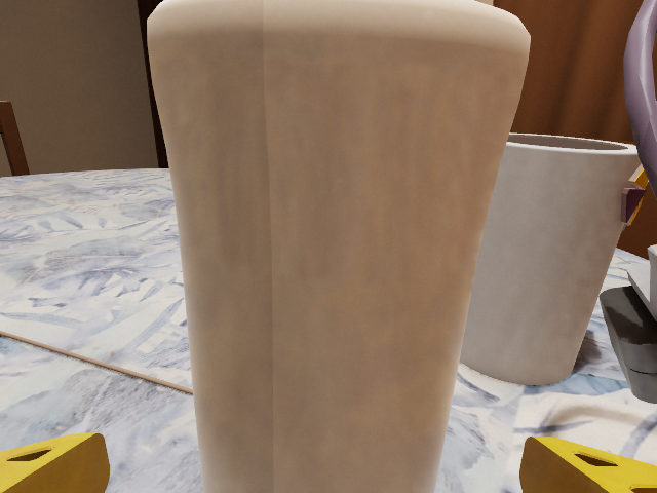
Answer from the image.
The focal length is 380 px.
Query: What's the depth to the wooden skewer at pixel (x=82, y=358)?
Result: 24.6 centimeters
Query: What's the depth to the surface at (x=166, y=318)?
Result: 29.7 centimeters
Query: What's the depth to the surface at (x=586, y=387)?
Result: 24.4 centimeters
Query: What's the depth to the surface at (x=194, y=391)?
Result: 7.1 centimeters
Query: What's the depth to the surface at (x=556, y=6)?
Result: 84.0 centimeters
